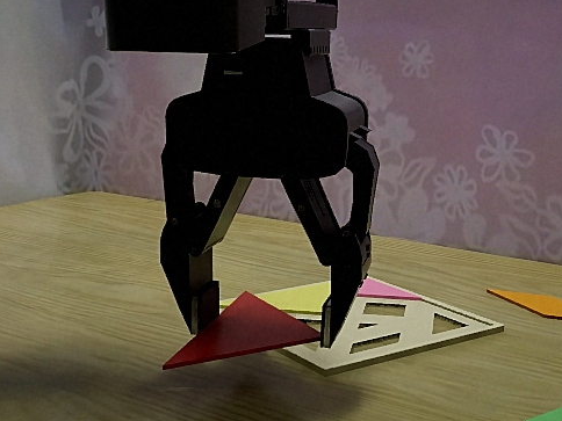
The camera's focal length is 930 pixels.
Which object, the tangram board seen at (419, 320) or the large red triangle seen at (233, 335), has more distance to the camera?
tangram board
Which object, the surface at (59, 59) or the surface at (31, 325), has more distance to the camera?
surface at (59, 59)
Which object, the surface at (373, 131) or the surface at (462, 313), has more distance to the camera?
surface at (373, 131)
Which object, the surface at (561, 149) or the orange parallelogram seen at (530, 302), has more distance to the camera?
surface at (561, 149)
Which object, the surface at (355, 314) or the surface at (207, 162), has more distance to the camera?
surface at (355, 314)
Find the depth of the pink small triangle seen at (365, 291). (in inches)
23.8
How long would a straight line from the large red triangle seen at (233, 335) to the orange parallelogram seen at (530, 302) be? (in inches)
9.1
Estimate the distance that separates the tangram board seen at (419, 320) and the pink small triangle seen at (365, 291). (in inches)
2.3
